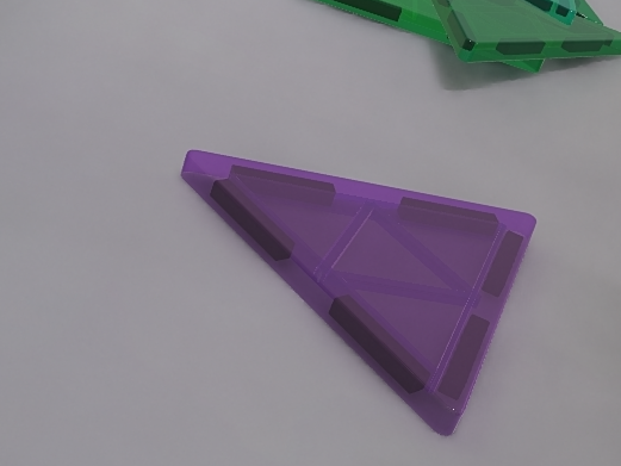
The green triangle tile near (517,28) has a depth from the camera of 290 mm.
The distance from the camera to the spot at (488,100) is 271 mm.
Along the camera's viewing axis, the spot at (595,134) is 274 mm out.
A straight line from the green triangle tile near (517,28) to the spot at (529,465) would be 162 mm long.
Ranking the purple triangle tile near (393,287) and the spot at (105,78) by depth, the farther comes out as the spot at (105,78).
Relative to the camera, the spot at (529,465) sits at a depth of 156 mm.
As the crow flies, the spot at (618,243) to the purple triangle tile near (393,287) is 72 mm.
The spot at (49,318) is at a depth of 150 mm.
